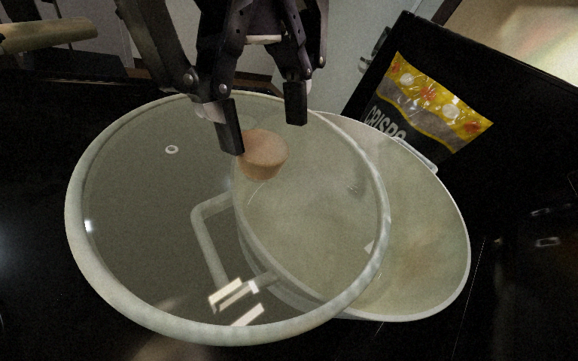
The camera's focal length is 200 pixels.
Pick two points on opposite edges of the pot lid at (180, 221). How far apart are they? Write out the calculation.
Actual span ≈ 22.2 cm
Endpoints: (65, 230), (389, 206)
Span in the image = √((389 - 65)² + (230 - 206)²) = 325 px
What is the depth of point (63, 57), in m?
1.06
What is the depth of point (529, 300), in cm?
12.1
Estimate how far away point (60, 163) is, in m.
0.23
